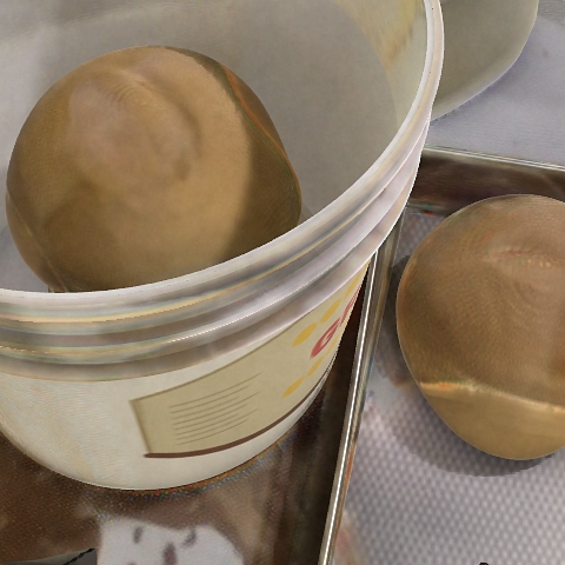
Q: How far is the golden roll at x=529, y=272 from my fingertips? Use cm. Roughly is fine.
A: 21
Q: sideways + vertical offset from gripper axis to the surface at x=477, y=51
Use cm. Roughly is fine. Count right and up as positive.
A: (+10, +17)
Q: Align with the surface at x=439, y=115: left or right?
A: right
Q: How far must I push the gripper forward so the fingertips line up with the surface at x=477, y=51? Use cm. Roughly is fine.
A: 28
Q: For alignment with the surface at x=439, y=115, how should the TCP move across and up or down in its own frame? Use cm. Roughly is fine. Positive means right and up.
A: (+8, +14)
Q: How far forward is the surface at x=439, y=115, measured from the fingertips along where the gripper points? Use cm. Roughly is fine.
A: 30
